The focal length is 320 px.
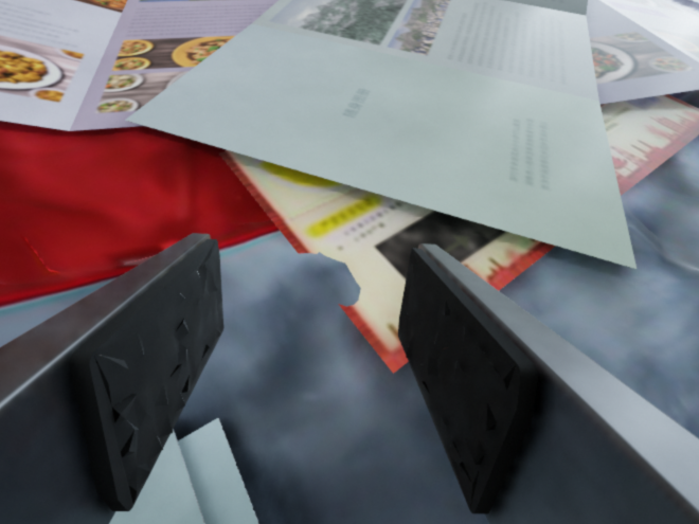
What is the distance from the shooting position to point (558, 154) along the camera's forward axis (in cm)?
16.1

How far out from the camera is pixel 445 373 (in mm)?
53

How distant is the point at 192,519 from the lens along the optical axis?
0.257ft

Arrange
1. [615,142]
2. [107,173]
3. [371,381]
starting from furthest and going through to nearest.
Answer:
[615,142] > [107,173] > [371,381]

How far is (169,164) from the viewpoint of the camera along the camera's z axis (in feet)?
0.457

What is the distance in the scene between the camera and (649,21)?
27.2cm

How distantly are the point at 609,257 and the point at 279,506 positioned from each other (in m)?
0.142

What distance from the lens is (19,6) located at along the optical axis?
18.3 centimetres

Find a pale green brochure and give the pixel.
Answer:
[503,40]

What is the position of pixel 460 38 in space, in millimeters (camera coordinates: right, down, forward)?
(73, -150, 226)

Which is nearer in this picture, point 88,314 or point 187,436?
point 88,314

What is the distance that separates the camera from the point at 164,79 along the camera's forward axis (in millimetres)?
174

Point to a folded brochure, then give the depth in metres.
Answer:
(230, 515), 0.082 metres

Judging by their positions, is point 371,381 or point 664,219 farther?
point 664,219

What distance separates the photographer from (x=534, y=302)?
0.128m

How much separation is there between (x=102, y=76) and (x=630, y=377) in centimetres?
28.0

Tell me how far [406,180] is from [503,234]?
0.046 m

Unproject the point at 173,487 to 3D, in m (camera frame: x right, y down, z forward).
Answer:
(-0.048, 0.061, 0.082)

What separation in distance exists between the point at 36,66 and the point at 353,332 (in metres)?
0.217
